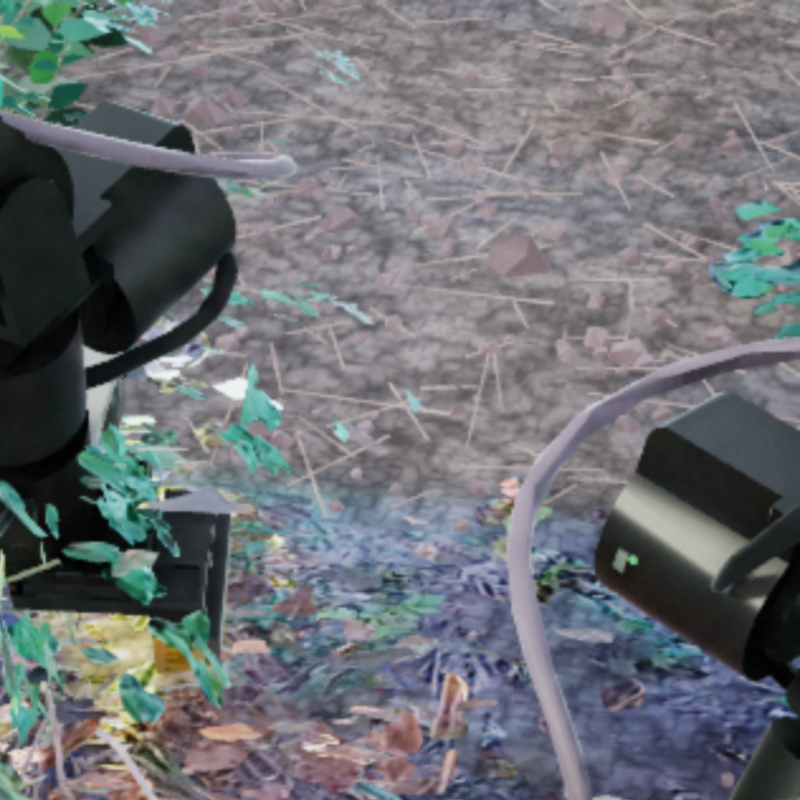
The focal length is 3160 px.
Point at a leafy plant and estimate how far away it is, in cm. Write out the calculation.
Pixel: (125, 510)
Edge pixels: (101, 511), (151, 486)
Span in pixels = √((151 - 101)² + (511 - 486)²) = 56 px
Physical span ≈ 2.0 cm
Depth = focal length · physical span / span in pixels = 3160 · 2.0 / 56 = 112.9 cm
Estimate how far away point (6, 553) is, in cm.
114.7
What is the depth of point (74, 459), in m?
1.12
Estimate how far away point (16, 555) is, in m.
1.15
